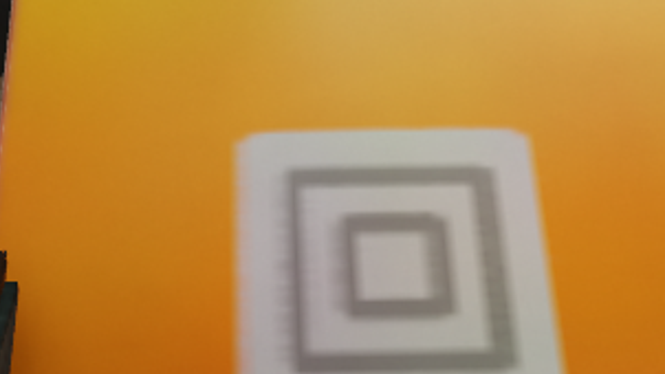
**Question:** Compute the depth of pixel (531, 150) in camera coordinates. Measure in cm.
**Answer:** Maybe 7.8 centimeters.

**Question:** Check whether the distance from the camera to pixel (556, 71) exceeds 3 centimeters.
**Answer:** yes

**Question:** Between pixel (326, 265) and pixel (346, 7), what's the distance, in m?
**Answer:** Roughly 0.021 meters in a straight line.

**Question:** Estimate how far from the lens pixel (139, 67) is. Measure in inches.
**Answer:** 3.1 inches, roughly.

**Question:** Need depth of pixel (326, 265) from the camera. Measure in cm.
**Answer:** Estimated at 7.3 centimeters.

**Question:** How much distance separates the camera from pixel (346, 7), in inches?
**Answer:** That's 3.2 inches.

